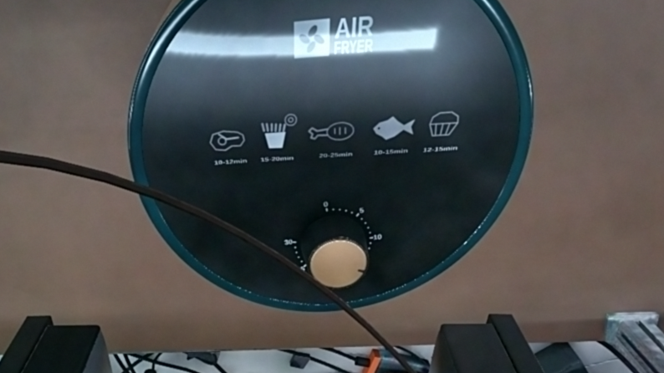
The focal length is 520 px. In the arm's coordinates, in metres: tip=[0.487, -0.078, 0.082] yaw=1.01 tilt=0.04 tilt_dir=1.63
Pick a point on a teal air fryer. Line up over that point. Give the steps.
Teal air fryer: at (344, 69)
Where the gripper would land: (260, 99)
Error right in the picture ≈ 0.041 m
Error up in the picture ≈ 0.014 m
Picture right, in the arm's axes = (cos(yaw), sin(yaw)) = (cos(1.01), sin(1.01)) = (0.532, 0.847)
Picture up, in the arm's axes = (-sin(yaw), cos(yaw)) = (-0.847, 0.532)
Move = error right × picture right + error up × picture up = 0.041 × (0.532, 0.847) + 0.014 × (-0.847, 0.532) = (0.010, 0.042) m
Goal = tip + move = (0.487, -0.078) + (0.010, 0.042) = (0.497, -0.036) m
Distance to move = √(0.010² + 0.042²) = 0.043 m
Already lined up (within 0.02 m)? 0.043 ≥ 0.02, so no
